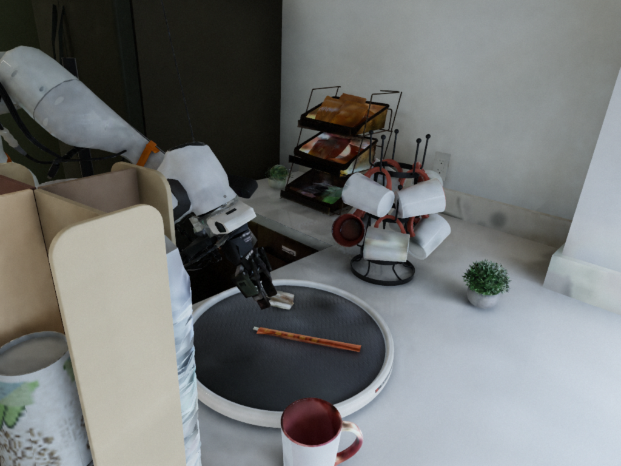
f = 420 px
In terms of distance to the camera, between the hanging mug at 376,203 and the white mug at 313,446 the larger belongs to the hanging mug.
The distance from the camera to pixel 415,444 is 69 centimetres.
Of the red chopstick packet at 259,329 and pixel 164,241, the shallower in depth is pixel 164,241.
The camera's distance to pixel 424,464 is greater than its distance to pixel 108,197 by 22 centimetres.
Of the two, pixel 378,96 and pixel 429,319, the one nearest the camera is pixel 429,319.
